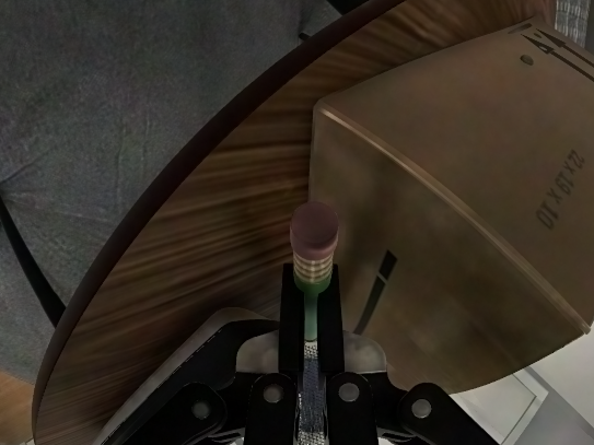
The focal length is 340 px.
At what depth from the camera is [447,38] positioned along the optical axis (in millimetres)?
132

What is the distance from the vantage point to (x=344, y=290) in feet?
0.567

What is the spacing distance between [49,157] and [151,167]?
20.8 cm

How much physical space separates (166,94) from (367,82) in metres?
0.540

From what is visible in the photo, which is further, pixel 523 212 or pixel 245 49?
pixel 245 49

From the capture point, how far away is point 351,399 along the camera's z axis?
0.077 meters

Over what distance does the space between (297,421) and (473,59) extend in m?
0.160

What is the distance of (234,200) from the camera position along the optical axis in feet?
0.379

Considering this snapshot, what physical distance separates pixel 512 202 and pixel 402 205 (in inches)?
1.31

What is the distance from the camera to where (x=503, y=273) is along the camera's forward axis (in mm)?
79

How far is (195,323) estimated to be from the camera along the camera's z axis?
161 mm

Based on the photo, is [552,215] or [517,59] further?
[517,59]

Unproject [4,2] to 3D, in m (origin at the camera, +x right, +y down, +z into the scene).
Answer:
(-0.389, -0.279, 0.263)

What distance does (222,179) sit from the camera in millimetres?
104

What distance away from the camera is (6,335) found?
1.972 feet

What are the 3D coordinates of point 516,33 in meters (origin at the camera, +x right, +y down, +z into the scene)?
(0.138, -0.118, 0.160)

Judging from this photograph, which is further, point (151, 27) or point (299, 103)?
point (151, 27)

